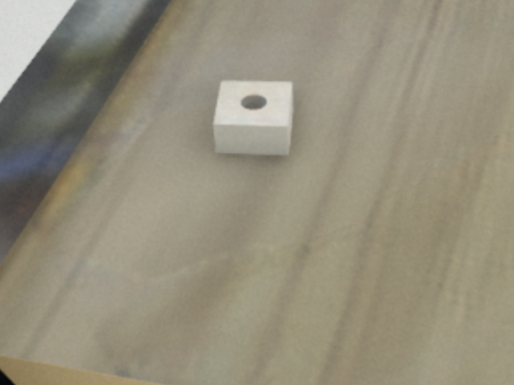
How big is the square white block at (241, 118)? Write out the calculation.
Actual size: about 3.0 cm
Edge pixels: (213, 118), (292, 118)
Size in pixels = 292 - 213 = 79 px
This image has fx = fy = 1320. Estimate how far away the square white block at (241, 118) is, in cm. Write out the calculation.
Depth = focal length * actual size / size in pixels = 1320 * 3.0 / 79 = 50.1 cm
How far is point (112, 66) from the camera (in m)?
0.572
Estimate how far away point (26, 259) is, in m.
0.472
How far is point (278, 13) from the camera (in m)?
0.600
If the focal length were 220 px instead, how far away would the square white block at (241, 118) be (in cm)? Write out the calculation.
Depth = focal length * actual size / size in pixels = 220 * 3.0 / 79 = 8.4 cm
